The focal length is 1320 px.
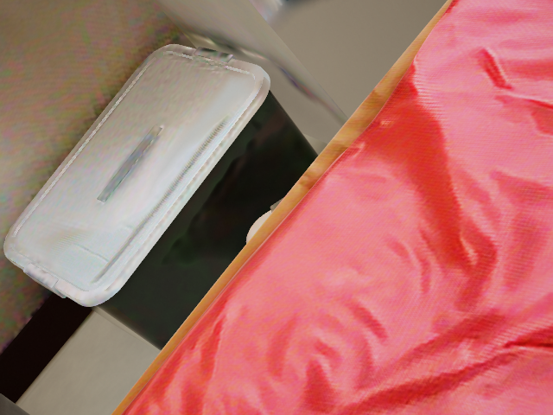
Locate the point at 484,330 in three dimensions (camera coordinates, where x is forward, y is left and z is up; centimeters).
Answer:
(112.5, -17.7, -10.5)

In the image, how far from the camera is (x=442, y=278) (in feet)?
3.912

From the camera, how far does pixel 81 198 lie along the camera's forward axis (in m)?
2.103

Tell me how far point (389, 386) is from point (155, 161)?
96.4cm

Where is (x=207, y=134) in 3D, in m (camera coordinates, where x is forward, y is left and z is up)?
(2.006, 0.104, 0.111)

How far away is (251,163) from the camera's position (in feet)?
6.664

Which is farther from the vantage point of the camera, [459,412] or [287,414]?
[287,414]

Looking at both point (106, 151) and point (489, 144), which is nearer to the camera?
point (489, 144)

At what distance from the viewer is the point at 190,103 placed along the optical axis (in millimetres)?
2086

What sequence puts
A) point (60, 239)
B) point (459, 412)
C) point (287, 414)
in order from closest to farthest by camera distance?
point (459, 412) < point (287, 414) < point (60, 239)

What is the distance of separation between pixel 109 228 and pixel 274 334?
2.552 ft

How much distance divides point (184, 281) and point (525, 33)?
847mm

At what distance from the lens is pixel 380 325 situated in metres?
1.206

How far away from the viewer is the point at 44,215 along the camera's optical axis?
213.7cm

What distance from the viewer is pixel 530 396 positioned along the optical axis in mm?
1060

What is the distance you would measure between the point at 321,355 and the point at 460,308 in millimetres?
146

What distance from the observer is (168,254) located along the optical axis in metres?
1.978

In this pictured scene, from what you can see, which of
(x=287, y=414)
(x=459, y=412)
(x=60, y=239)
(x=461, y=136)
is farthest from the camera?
(x=60, y=239)

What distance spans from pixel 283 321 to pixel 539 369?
0.295 m

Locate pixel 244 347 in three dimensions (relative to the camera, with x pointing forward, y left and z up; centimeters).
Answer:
(128.7, 3.1, -13.6)

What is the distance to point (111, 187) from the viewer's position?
2070mm

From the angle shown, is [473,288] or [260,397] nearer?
[473,288]

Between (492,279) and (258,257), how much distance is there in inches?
11.33
